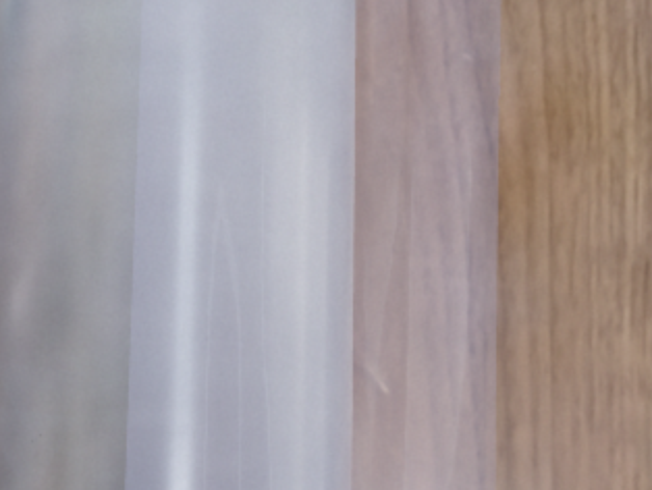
Query: Estimate the extra distance from the camera to the spot at (x=565, y=453) compared with the spot at (x=123, y=57). Say it as you would aloud.
Result: Two hundred sixty-four millimetres
Query: Identify the one closer to the camera: the spot at (x=524, y=57) or the spot at (x=55, y=250).
Result: The spot at (x=55, y=250)
Query: Distance of the spot at (x=55, y=250) relative to the spot at (x=123, y=57)? Say it as you would aloud.
Result: Twenty-two millimetres
Query: What's the range from the camera to the spot at (x=532, y=451)? Say it as you would aloud.
Result: Four hundred twenty millimetres
